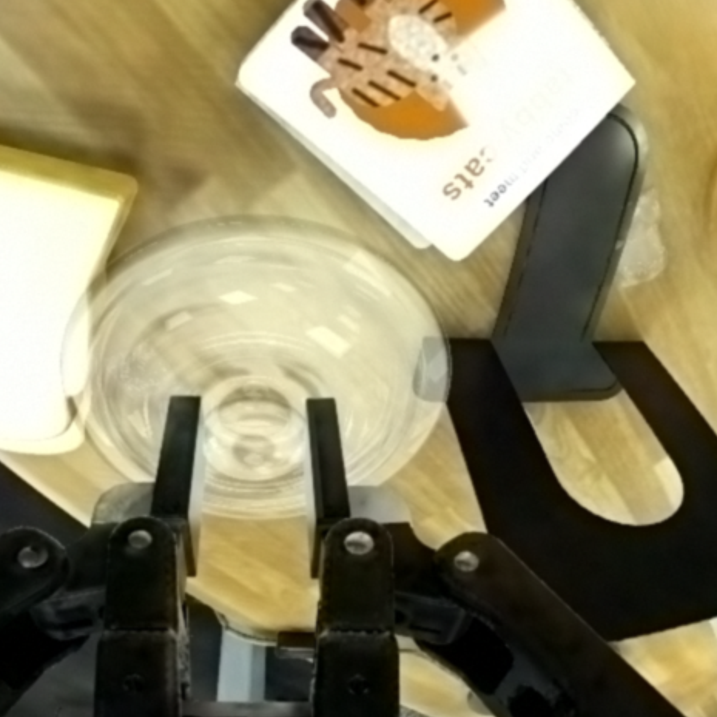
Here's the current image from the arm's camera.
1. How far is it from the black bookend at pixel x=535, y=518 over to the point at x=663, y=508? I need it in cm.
25.6 cm.
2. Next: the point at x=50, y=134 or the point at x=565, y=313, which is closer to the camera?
The point at x=50, y=134.
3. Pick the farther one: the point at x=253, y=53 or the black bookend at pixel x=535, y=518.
The black bookend at pixel x=535, y=518.
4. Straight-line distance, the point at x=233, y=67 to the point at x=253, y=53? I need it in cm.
4.1 cm.
